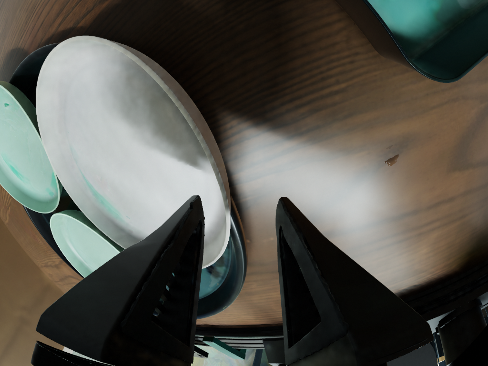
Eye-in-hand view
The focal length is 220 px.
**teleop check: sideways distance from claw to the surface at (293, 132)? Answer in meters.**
0.031 meters right.

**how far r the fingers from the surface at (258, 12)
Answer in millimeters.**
Roughly 103 millimeters.

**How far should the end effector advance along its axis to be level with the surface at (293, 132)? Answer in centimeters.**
Roughly 4.6 centimeters.

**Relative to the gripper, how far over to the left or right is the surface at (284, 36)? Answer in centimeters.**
2.3 centimeters right.

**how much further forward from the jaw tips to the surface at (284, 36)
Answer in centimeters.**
Roughly 5.5 centimeters.

